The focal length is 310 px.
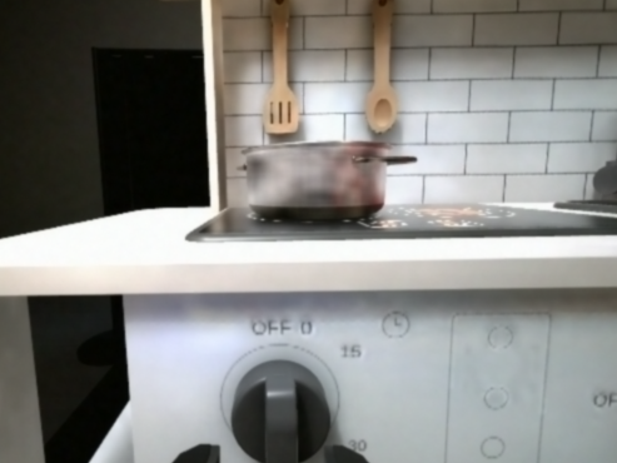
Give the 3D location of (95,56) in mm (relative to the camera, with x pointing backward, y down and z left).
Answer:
(-914, -574, 708)

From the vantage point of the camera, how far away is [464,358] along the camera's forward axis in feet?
0.488

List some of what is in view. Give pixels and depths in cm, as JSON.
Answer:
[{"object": "wooden spoon", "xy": [387, 96], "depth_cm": 36.3}, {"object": "wooden slotted spatula", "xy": [279, 56], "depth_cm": 34.2}, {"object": "silver pot", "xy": [352, 185], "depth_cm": 21.6}]

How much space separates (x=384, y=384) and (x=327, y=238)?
7.0cm

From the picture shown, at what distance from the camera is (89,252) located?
0.431ft

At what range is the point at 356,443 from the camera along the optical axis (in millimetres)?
149

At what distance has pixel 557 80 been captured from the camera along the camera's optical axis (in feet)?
1.350

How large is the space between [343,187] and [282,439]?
147mm

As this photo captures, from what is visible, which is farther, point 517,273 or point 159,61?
point 159,61

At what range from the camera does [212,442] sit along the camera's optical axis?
140 mm

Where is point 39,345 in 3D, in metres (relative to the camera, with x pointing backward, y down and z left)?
(-1.047, 0.425, 1.010)

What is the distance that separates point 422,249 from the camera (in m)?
0.146

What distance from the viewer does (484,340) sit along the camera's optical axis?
14.9 centimetres

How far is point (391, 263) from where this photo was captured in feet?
0.420

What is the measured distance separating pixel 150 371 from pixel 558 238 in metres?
0.206

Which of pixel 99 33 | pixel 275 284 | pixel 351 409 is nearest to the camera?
pixel 275 284

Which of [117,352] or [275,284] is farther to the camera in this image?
[117,352]

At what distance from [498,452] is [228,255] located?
0.149 m
